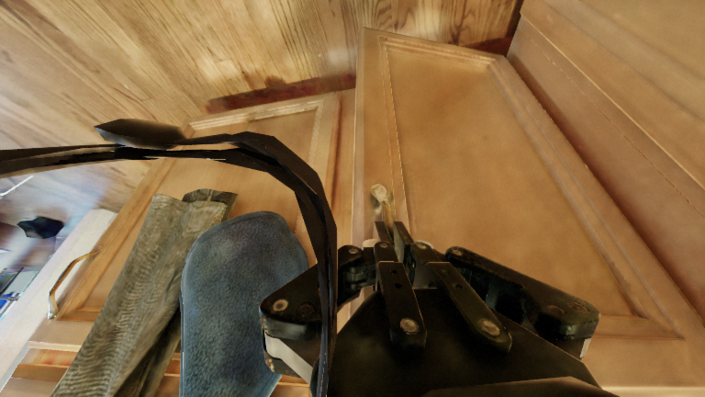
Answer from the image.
Prompt: What's the camera's distance to the surface at column 218, row 259? No need to be exact.
Response: 10 inches

Prompt: Which one is farther, camera-wise: the surface at column 129, row 170 or the surface at column 308, row 287?
Response: the surface at column 129, row 170

Prompt: Could you work out the distance between the surface at column 263, row 252 and the surface at column 157, row 261? No need to be exact.
Response: 6 inches

Prompt: Tell me the distance from the viewpoint to the surface at column 157, row 261. No need to be exact.
Response: 12 inches

Prompt: Estimate how far from the lens the surface at column 263, row 252 is. No need to be exact.
Response: 12 inches

Prompt: How far is the surface at column 585, row 93 away from the surface at column 218, row 259? No need to be exact.
Response: 22 inches

Prompt: How far back from the surface at column 585, row 93 is the surface at column 433, row 42 along the optical axis? No need to be exact.
Response: 5 inches

